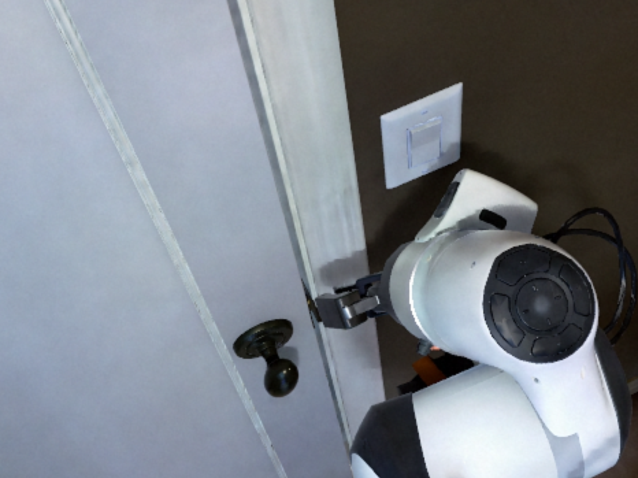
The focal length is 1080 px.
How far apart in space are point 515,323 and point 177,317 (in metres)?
0.508

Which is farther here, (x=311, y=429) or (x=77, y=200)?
(x=311, y=429)

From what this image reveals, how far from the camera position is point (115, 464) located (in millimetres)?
1327

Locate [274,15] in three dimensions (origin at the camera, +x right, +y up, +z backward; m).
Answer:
(-0.030, 0.150, -0.727)

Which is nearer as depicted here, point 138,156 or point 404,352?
point 138,156

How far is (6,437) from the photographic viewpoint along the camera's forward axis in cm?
113.5

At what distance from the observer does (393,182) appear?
0.987 metres

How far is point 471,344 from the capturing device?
0.661 metres

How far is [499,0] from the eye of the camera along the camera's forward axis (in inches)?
32.64

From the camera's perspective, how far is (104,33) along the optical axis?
68.0 cm

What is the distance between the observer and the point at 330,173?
919 mm

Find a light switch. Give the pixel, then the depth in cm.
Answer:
[427, 139], 94.1 cm

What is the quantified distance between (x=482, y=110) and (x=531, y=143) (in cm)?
11.0

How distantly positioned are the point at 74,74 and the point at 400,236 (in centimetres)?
46.3

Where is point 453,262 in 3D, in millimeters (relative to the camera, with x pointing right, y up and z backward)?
(85, -15, -681)

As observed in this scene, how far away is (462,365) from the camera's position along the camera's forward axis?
0.807 m

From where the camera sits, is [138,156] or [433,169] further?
[433,169]

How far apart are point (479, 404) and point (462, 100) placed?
0.336 meters
